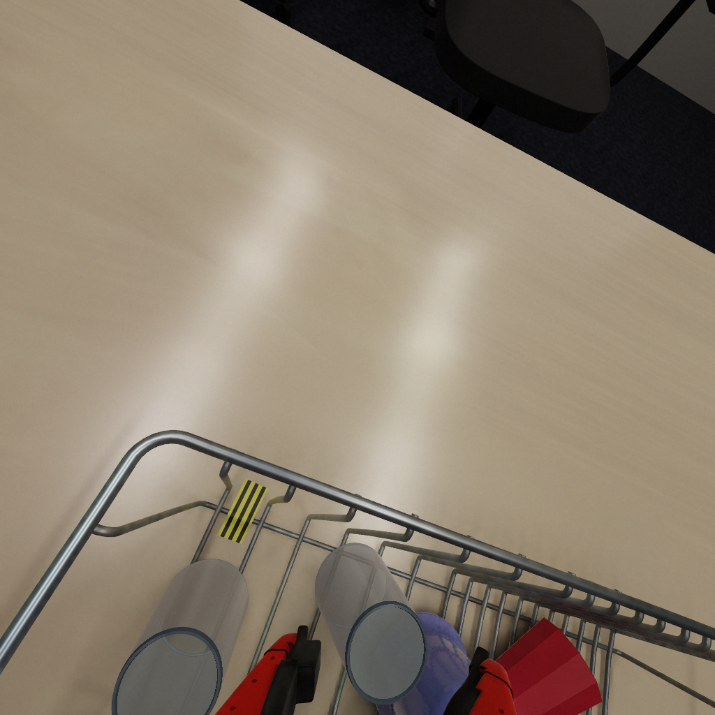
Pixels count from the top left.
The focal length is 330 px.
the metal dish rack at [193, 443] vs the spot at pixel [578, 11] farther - the spot at pixel [578, 11]
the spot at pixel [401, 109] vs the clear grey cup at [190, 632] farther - the spot at pixel [401, 109]
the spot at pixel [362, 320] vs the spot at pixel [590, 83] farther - the spot at pixel [590, 83]
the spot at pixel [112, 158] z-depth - 24.3 cm
